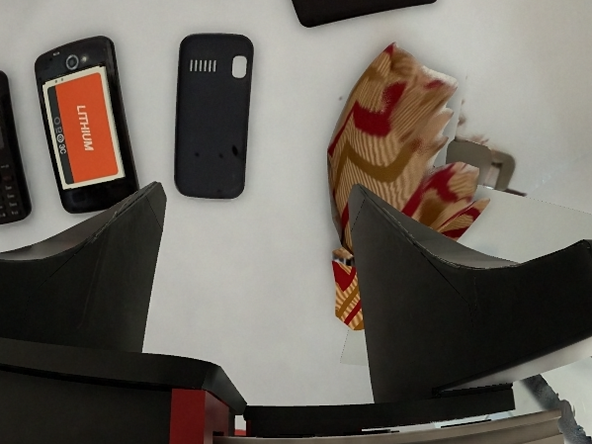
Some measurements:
the black back cover near column 211, row 133 depth from viewpoint - 283 mm
which farther the spot at column 297, row 407 vs the black open back phone near column 98, row 48 - The black open back phone near column 98, row 48
direct distance the black open back phone near column 98, row 48–the orange phone battery near column 83, row 156 - 81 mm
camera-nearest of the spot at column 402, row 282 and the spot at column 18, row 142 - The spot at column 402, row 282
depth to the spot at column 405, row 150 - 259 mm
